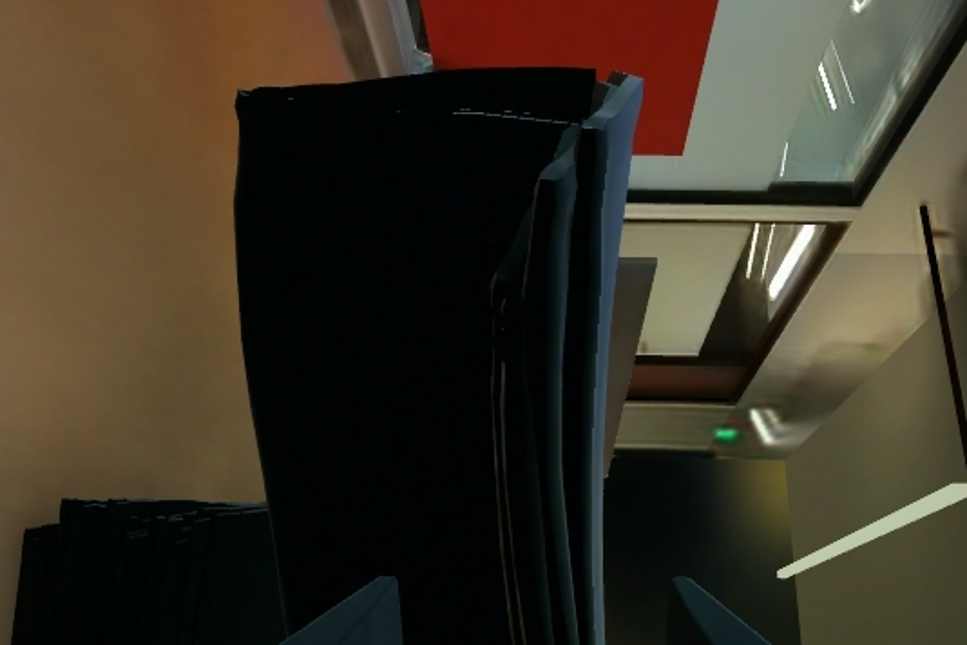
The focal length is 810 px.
hmm, the point at (348, 133)... left of my hand or right?
Left

Estimate the distance between the fingertips and the folded black towel at pixel (449, 432).
0.076 metres

How far forward along the gripper's axis does the point at (348, 133) sit relative to the gripper's fingertips?
0.076 metres

Camera frame question: should the TCP go up or down to point at the point at (348, 133)?
Up

